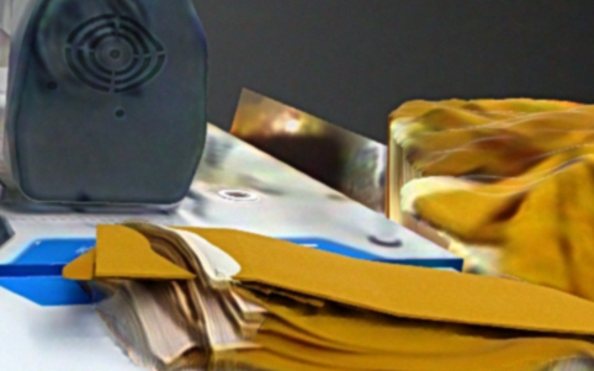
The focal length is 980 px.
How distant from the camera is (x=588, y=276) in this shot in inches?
33.76

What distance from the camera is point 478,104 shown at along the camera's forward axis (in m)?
1.723

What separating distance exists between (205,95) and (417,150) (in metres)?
0.599

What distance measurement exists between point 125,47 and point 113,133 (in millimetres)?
75

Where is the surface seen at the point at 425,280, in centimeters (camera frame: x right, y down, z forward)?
(9.6, 7.1, 73.5)

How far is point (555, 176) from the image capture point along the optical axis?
996 millimetres

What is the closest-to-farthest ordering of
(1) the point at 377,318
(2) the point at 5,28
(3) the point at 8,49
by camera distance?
(1) the point at 377,318
(2) the point at 5,28
(3) the point at 8,49

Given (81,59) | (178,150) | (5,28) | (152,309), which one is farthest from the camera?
(5,28)

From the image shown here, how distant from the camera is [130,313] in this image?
61.6 cm

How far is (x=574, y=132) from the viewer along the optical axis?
120.9 cm

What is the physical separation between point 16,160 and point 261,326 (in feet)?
1.045

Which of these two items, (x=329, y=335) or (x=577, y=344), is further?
(x=577, y=344)

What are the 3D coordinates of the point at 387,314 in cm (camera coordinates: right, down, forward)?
(6.1, 8.7, 66.2)

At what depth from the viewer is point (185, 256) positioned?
0.630 meters

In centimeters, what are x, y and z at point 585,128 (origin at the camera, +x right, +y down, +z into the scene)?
(36.1, -7.1, 122.5)

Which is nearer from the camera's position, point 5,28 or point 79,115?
point 79,115

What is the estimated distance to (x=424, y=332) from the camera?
65.4cm

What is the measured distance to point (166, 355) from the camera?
1.915 ft

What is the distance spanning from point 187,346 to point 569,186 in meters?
0.511

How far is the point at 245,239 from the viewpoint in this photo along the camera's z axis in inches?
28.11

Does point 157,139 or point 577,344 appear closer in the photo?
point 577,344

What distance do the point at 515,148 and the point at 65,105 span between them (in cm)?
62.3

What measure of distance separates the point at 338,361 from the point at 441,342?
0.080 metres
